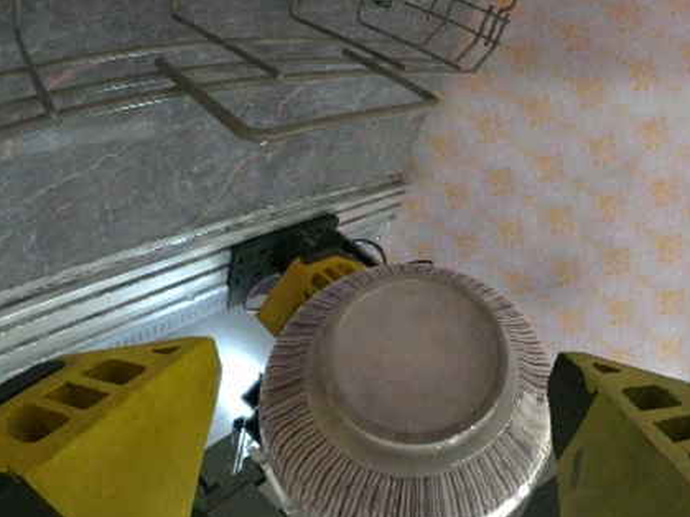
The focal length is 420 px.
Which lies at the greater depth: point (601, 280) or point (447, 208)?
point (447, 208)
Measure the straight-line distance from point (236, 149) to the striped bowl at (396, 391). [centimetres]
36.2 cm
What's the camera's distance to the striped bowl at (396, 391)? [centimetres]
10.2 cm
